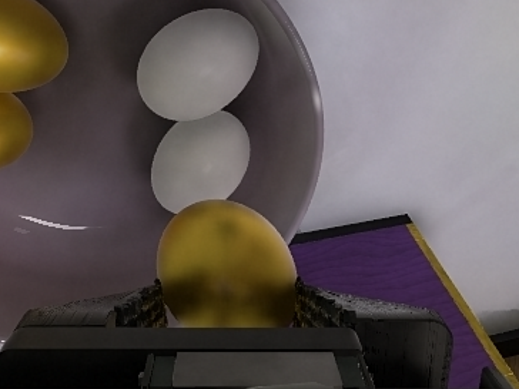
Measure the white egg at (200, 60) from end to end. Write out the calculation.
Physical span ~ 5.7 cm
Edges: (151, 109), (244, 17)
Span in the image = sqrt((244 - 151)**2 + (109 - 17)**2) = 131 px
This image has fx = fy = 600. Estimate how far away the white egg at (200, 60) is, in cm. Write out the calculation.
Distance from the camera = focal length * physical span / span in the image = 600 * 5.7 / 131 = 26.1 cm
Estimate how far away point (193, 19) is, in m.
0.253
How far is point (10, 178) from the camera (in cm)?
31.6
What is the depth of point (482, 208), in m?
0.378
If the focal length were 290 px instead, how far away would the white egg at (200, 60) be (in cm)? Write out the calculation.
Distance from the camera = focal length * physical span / span in the image = 290 * 5.7 / 131 = 12.6 cm
